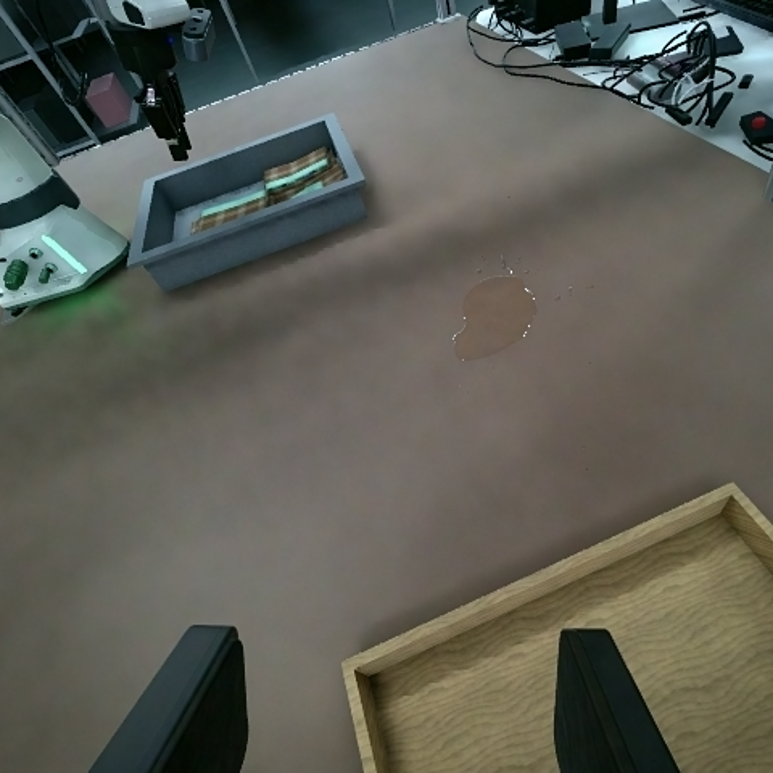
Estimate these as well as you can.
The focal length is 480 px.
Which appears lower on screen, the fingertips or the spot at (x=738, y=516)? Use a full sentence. The fingertips are lower in the frame.
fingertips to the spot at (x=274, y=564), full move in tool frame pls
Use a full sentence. The gripper should go 14.0 cm left, 18.9 cm down and 34.5 cm forward.
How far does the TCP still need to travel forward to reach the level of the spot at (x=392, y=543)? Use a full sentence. In the gripper's forward direction, the gap from the tips to the spot at (x=392, y=543) measures 33.8 cm.
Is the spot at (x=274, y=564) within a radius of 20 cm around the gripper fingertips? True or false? false
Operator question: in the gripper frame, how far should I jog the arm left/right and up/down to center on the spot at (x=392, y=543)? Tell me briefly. Go 2.9 cm left and 16.4 cm down.
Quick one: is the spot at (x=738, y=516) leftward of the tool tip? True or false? false
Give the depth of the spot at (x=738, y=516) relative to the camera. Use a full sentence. The camera sees the spot at (x=738, y=516) at a depth of 36.8 cm.
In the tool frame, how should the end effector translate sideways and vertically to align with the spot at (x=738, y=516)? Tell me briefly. It's 24.1 cm right and 10.7 cm down.
